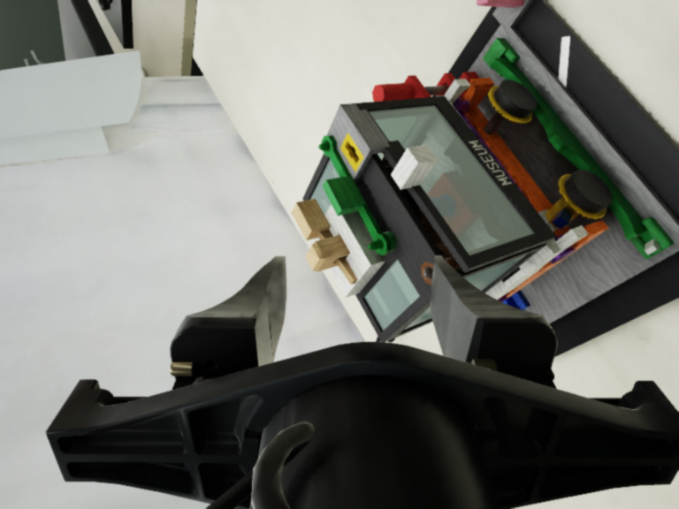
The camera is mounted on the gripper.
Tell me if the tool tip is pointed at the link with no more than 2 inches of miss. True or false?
True.

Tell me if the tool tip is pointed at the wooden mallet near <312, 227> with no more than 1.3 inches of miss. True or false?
False.

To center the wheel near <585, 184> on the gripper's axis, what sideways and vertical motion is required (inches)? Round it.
Right 7 inches / down 1 inch.

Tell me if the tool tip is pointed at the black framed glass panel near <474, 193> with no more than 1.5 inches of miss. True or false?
False.

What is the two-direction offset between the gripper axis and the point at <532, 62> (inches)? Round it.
In the end effector's frame, pointing the fingers straight at the point at <532, 62> calls for a shift of 6 inches right and 2 inches up.

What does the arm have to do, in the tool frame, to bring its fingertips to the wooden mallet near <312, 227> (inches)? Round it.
Move 1 inch to the left, 2 inches down and 6 inches forward.

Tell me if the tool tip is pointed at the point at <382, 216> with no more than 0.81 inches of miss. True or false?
False.

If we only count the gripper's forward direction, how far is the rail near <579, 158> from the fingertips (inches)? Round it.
~8 inches.

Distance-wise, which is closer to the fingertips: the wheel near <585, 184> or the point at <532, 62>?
The wheel near <585, 184>.

